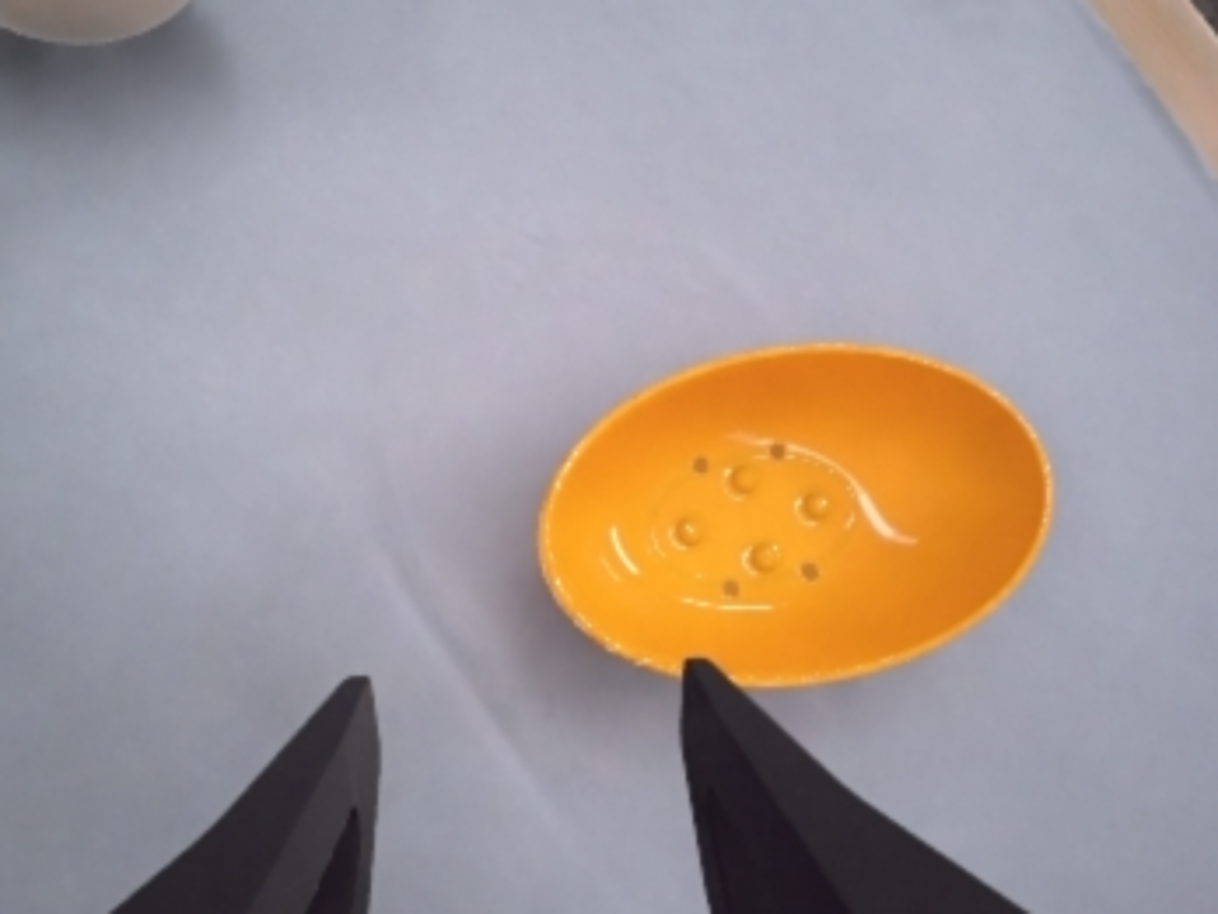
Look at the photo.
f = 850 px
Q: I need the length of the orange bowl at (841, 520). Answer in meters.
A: I'd guess 0.126 meters.
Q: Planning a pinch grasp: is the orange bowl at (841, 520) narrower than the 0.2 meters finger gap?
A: yes
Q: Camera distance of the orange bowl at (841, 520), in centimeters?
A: It's about 23.2 centimeters away.
